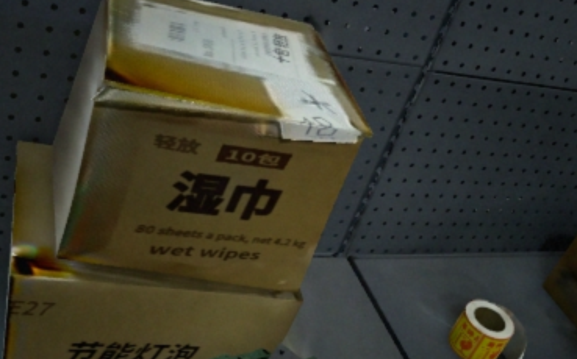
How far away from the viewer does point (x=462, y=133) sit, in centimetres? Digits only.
97.8

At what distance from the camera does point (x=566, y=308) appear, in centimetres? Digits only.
107.0

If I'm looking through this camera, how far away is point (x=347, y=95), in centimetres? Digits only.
63.3

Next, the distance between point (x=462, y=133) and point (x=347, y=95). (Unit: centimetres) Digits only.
38.8

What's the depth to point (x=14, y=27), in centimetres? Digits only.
69.4

